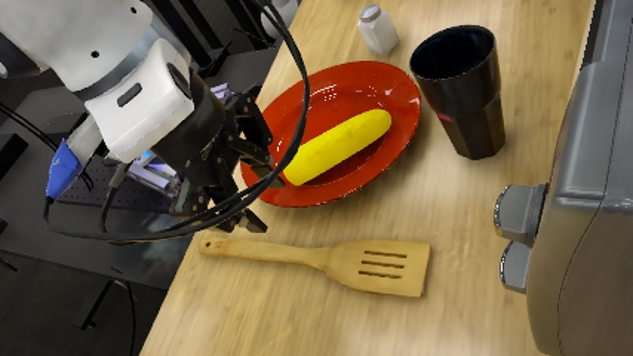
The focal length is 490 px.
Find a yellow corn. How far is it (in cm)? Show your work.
Location: (365, 131)
Opposite edges: (284, 175), (388, 113)
Size in the image = sqrt((388 - 284)**2 + (175 - 113)**2) = 121 px
Actual size ~ 14.7 cm
Distance = focal length * actual size / size in the image = 490 * 14.7 / 121 = 59.5 cm
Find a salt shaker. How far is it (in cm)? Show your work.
Location: (375, 27)
Opposite edges: (366, 6), (388, 51)
Size in the image = sqrt((388 - 366)**2 + (51 - 6)**2) = 50 px
Actual size ~ 7.4 cm
Distance = focal length * actual size / size in the image = 490 * 7.4 / 50 = 72.5 cm
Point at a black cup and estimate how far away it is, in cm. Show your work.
Location: (452, 66)
Opposite edges: (449, 28), (466, 157)
Size in the image = sqrt((466 - 449)**2 + (157 - 28)**2) = 130 px
Actual size ~ 13.7 cm
Distance = focal length * actual size / size in the image = 490 * 13.7 / 130 = 51.6 cm
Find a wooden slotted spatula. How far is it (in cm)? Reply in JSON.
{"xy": [349, 257], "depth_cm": 51.6}
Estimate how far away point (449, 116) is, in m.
0.475
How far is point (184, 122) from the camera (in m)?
0.382
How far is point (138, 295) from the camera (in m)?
1.898
